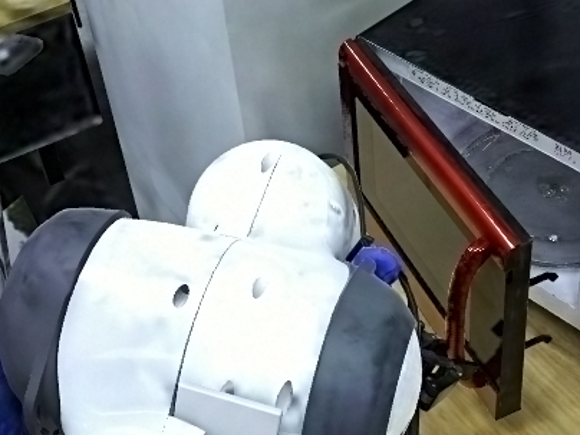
From the look of it, the surface at (253,373) is 0.55 m from the camera.
Going straight from the surface at (253,373) to the surface at (497,106) covers 0.75 m.
The estimated depth of the surface at (497,106) from the camera is 1.23 m.
The surface at (148,320) and the surface at (391,237) are 0.87 m apart.
